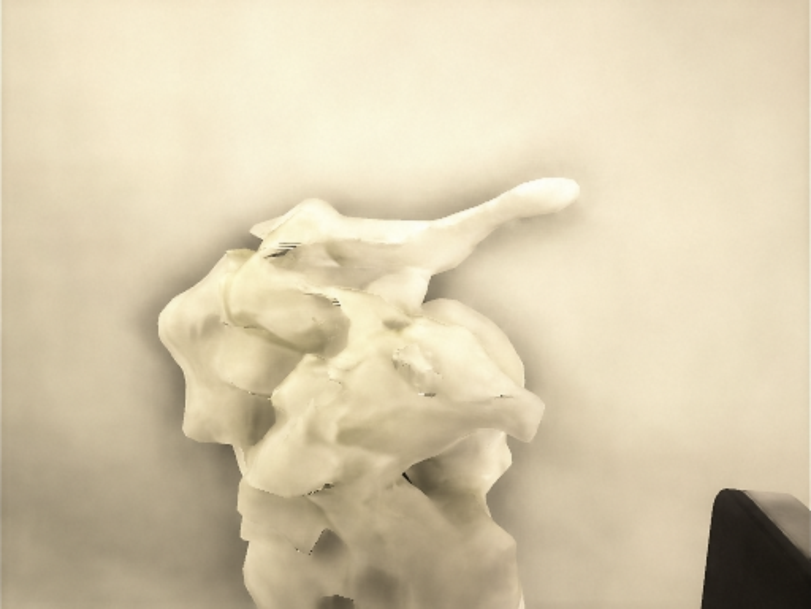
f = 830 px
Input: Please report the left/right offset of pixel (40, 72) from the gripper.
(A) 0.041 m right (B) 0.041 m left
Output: B
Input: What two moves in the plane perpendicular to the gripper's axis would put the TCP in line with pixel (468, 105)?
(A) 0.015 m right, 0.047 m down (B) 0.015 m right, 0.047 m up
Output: B
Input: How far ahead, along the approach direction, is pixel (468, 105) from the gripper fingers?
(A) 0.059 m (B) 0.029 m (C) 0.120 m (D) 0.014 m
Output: B
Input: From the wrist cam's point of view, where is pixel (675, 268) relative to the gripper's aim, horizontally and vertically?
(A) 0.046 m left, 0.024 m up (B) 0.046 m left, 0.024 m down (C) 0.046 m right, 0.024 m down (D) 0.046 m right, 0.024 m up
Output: D
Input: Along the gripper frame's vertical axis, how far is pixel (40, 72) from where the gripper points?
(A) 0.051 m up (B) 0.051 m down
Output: A
